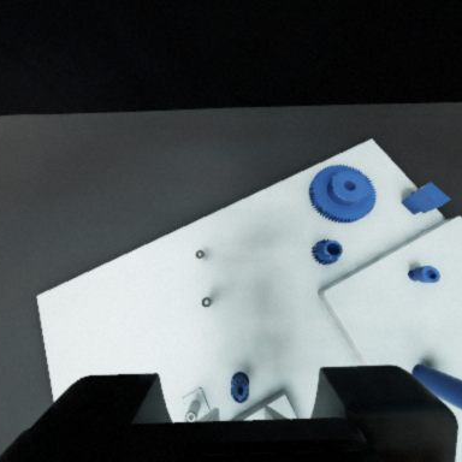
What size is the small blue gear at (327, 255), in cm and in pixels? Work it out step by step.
Physical size ~ 2.3 cm
Edge pixels: (327, 239), (327, 264)
Size in the image = 264 - 239 = 25 px
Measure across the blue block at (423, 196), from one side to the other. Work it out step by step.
Physical size ~ 2.3 cm
Edge pixels: (419, 188), (431, 210)
Size in the image = sqrt((431 - 419)**2 + (210 - 188)**2) = 25 px
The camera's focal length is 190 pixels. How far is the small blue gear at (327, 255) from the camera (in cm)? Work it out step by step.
Depth = focal length * physical size / size in the image = 190 * 2.3 / 25 = 17.5 cm
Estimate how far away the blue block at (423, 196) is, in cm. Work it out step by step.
Depth = focal length * physical size / size in the image = 190 * 2.3 / 25 = 17.5 cm
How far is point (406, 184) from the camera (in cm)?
19.7
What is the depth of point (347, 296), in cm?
15.3
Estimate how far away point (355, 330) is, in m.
0.145
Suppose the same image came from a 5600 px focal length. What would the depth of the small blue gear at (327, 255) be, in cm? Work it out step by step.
Depth = focal length * physical size / size in the image = 5600 * 2.3 / 25 = 515.2 cm
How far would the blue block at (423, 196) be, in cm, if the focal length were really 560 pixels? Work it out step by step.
Depth = focal length * physical size / size in the image = 560 * 2.3 / 25 = 51.5 cm
